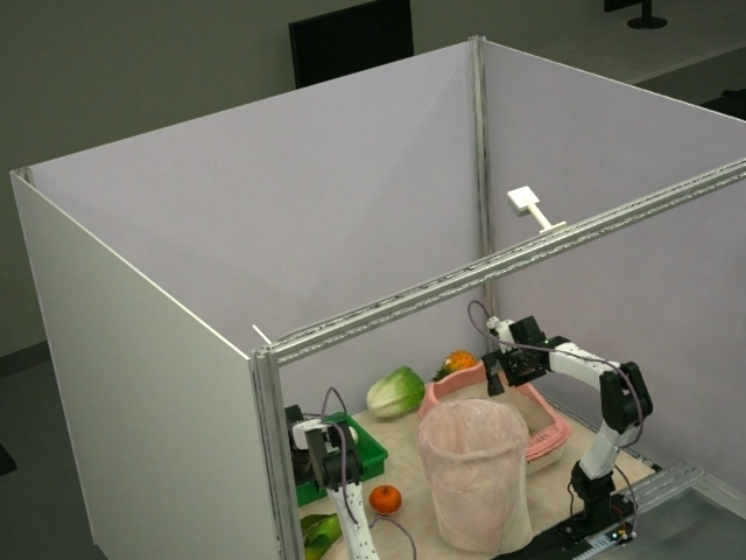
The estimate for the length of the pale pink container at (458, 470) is 35 cm.
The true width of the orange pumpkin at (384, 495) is 8 cm.
